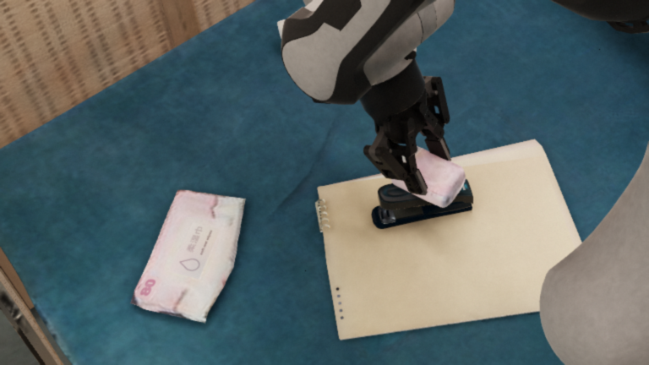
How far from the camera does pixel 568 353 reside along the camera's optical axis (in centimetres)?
70.0

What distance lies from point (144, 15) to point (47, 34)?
0.592 feet

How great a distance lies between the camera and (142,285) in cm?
114.3

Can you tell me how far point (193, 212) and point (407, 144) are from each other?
295mm

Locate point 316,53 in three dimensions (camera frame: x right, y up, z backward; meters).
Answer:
(-0.007, 0.114, -0.840)

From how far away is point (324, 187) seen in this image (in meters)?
1.218

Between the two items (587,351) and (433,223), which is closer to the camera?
(587,351)

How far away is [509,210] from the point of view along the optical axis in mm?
1175

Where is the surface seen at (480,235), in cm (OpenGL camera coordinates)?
(19.0, -6.4, -115.8)

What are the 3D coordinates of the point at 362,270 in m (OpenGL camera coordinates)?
(0.046, -0.106, -1.144)

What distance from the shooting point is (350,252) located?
1.160 metres

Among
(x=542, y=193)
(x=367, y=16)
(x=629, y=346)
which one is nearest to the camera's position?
(x=629, y=346)

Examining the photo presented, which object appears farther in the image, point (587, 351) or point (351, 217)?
point (351, 217)

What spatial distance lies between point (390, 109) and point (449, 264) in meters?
0.221

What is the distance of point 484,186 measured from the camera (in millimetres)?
1198

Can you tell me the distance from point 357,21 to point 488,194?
477 mm

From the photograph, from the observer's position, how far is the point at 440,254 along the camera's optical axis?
1.148 meters

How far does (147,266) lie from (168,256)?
2.8 cm

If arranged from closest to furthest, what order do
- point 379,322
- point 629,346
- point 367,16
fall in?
point 629,346
point 367,16
point 379,322

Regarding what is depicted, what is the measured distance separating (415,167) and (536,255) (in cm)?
18.8

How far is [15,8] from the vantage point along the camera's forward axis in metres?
1.494

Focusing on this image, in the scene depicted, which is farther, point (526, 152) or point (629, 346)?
point (526, 152)

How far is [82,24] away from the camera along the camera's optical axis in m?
1.596
